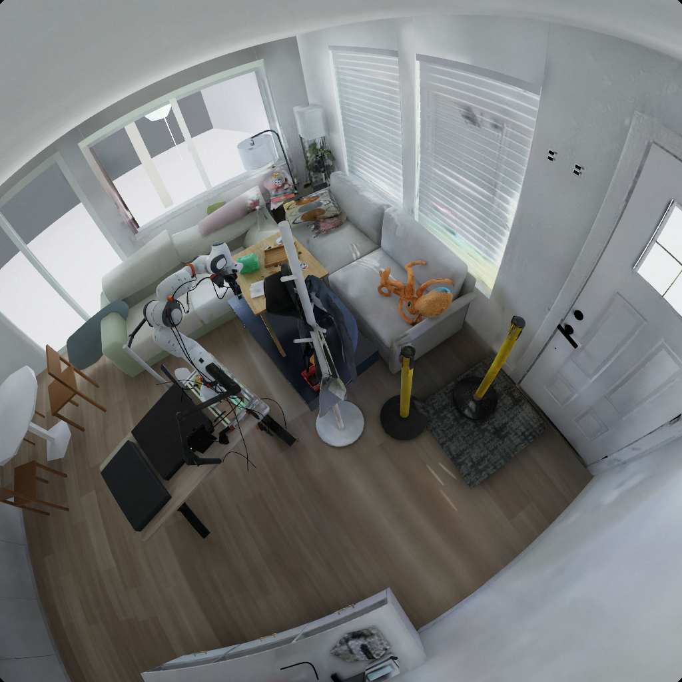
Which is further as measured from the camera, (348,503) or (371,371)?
(371,371)

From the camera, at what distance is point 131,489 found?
1520 millimetres

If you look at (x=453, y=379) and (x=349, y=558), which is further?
(x=453, y=379)

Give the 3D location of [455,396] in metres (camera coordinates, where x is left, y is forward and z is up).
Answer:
(-0.860, 2.365, -0.419)

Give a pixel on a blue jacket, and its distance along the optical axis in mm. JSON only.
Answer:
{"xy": [332, 307], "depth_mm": 1359}

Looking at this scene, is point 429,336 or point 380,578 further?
point 429,336

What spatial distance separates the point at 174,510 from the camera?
1.50m

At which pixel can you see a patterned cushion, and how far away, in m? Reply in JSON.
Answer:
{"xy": [307, 208], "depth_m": 2.972}

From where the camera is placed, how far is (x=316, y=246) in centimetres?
298.4

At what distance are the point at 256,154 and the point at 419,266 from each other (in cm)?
181.8

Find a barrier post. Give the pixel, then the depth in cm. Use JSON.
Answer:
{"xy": [403, 419], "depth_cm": 228.8}

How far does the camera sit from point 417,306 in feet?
7.14

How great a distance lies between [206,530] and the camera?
1.96m

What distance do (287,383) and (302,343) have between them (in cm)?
114.8

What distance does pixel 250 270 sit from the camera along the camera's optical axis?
2046mm

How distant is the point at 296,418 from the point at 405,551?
4.166ft

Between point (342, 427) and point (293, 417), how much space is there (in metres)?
0.40

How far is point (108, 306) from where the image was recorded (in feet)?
8.79

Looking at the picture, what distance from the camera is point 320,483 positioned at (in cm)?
217.6

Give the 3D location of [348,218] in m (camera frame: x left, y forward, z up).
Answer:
(-0.074, 3.032, 1.182)
